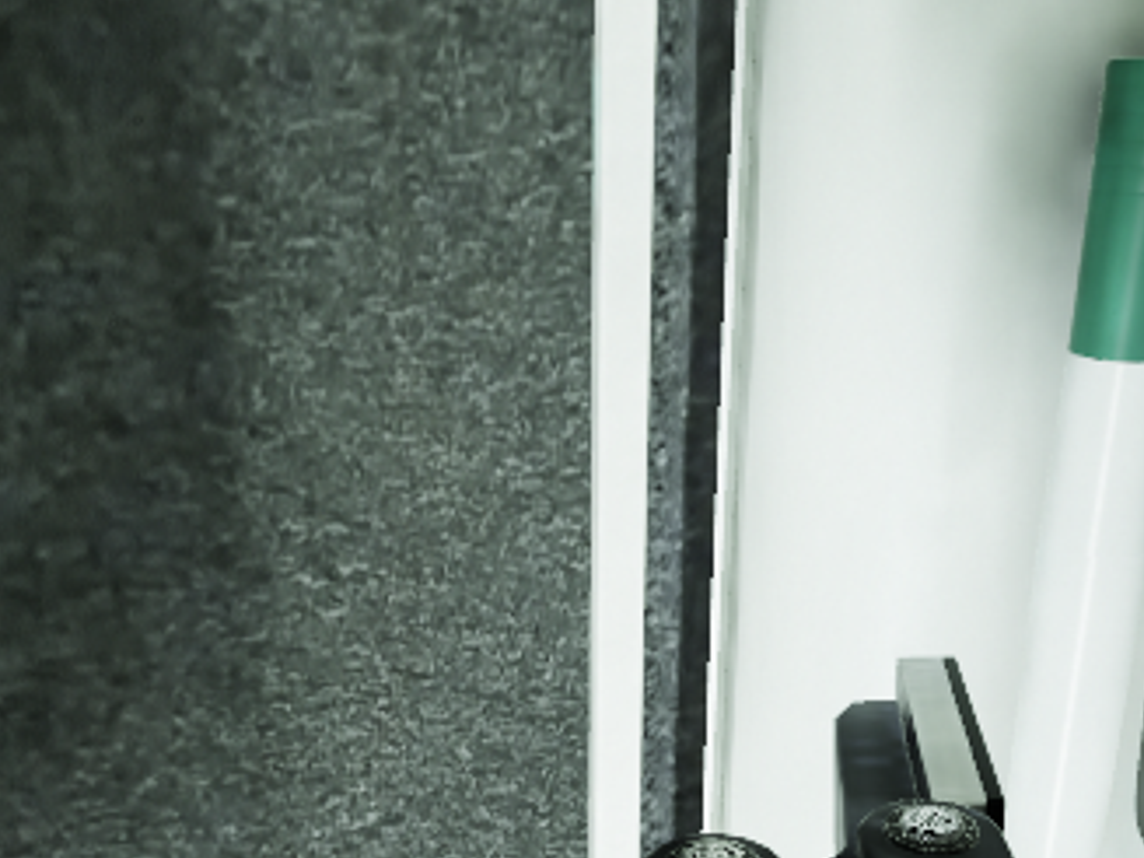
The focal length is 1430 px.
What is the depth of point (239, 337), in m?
0.822
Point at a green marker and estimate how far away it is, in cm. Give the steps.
Pixel: (1117, 499)
Edge pixels: (1029, 625), (1136, 640)
Size in the image = √((1136 - 1029)² + (640 - 625)²) = 108 px
Real size ≈ 1.7 cm
Depth = focal length × real size / size in the image = 1430 × 1.7 / 108 = 22.5 cm
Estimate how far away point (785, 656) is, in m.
0.232
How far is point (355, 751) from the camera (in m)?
0.932
